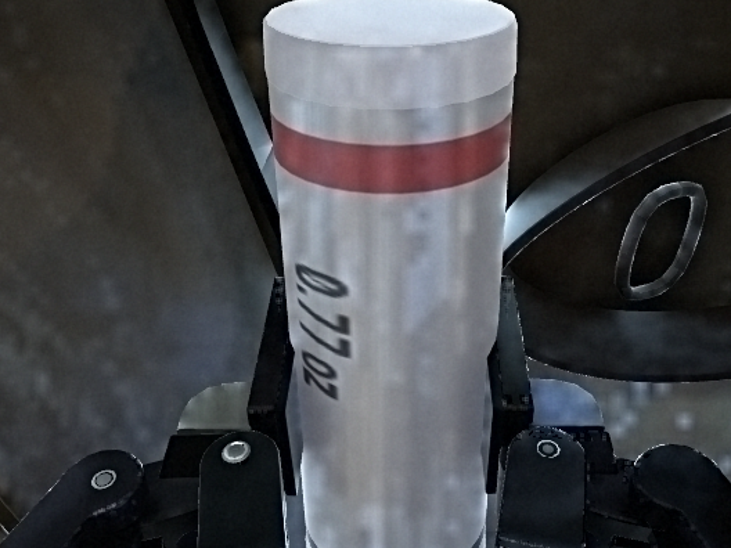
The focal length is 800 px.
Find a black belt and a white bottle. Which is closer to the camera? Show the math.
Black belt: pixel (248, 129), depth ≈ 23.8 cm
White bottle: pixel (375, 475), depth ≈ 14.2 cm
Depths: 14.2 < 23.8
Closer: white bottle
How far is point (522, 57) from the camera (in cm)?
22.9
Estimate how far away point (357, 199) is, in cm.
11.7
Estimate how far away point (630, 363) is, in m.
0.240
